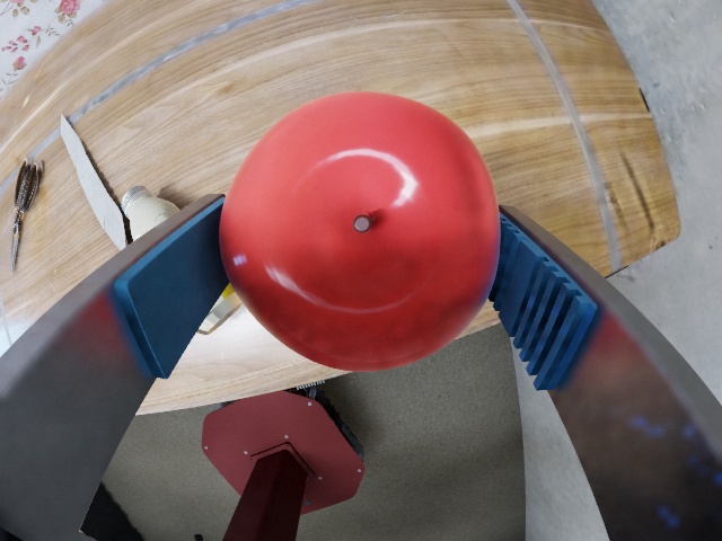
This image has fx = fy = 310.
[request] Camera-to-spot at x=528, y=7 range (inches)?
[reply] 12.2 inches
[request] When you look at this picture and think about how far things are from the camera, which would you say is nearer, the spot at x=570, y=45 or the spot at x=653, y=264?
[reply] The spot at x=570, y=45
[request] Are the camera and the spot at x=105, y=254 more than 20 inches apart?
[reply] No
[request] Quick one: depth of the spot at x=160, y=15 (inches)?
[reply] 11.6 inches
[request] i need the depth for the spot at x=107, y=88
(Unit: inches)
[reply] 11.8 inches
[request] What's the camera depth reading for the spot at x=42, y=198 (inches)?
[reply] 12.0 inches
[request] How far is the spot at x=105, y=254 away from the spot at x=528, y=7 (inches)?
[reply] 28.1 inches
